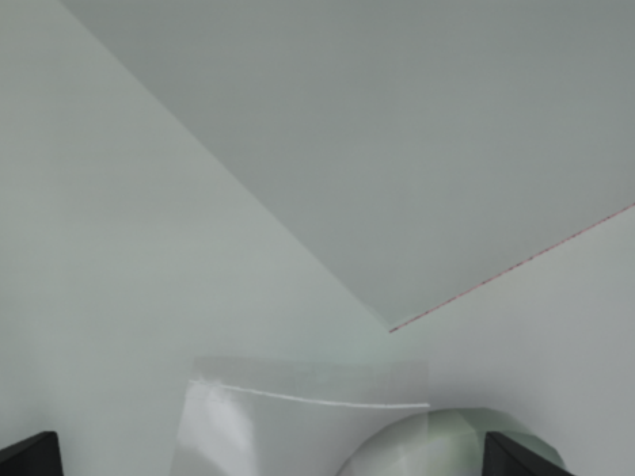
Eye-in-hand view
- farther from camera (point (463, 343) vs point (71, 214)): Point (463, 343).
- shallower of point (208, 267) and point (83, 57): Point (83, 57).
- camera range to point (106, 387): 16.2 cm.
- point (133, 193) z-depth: 14.5 cm.
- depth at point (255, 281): 16.0 cm.
